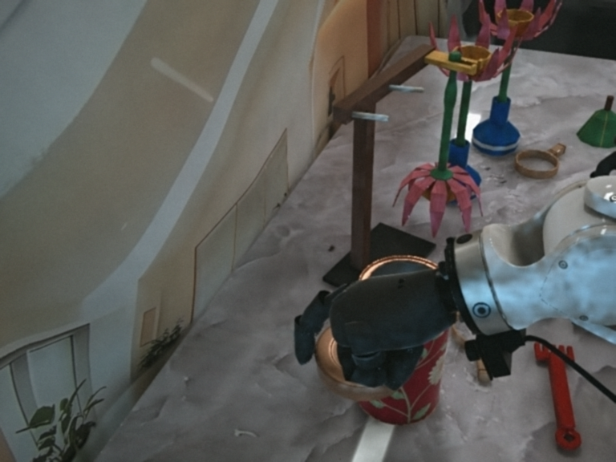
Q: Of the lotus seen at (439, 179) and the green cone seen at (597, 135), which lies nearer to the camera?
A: lotus
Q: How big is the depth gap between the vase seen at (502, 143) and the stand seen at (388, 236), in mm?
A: 174
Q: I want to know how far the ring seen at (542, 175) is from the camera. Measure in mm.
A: 1179
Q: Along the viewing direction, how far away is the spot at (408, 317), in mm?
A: 518
